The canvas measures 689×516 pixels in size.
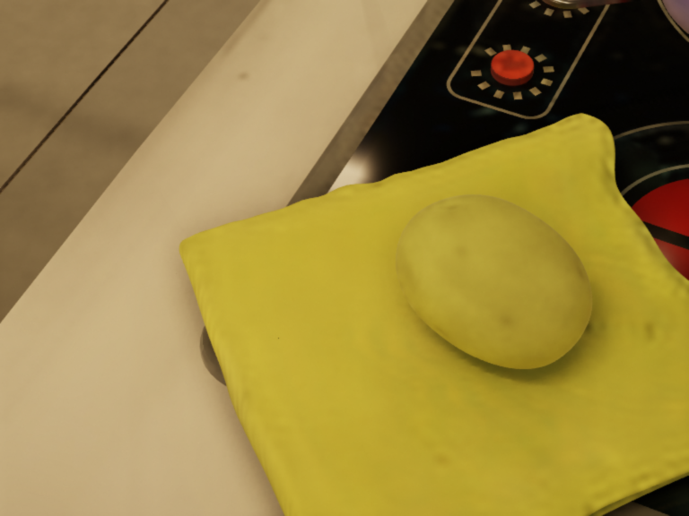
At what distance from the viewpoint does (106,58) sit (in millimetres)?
1380

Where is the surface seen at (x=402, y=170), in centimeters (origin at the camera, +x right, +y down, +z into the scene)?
(1.5, -2.3, 35.0)

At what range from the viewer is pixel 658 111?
0.361 metres

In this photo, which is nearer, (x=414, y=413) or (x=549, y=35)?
(x=414, y=413)

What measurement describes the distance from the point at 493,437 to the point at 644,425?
33 millimetres

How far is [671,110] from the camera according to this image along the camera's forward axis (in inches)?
14.22

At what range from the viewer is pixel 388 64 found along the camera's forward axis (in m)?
0.375

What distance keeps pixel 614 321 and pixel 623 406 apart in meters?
0.023

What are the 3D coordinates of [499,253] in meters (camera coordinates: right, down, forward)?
(0.032, -0.001, 0.281)

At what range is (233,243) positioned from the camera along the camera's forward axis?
32.6cm

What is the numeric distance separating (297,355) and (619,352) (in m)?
0.073

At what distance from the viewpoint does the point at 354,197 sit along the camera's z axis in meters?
0.333

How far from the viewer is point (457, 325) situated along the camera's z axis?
0.939 ft

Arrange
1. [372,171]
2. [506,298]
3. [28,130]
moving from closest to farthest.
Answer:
1. [506,298]
2. [372,171]
3. [28,130]

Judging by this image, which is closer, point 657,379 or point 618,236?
point 657,379

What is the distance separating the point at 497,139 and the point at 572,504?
4.42 inches

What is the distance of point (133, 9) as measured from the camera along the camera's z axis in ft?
4.680

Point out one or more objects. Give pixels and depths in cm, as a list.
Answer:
- yellow potato (489, 265): 28.1 cm
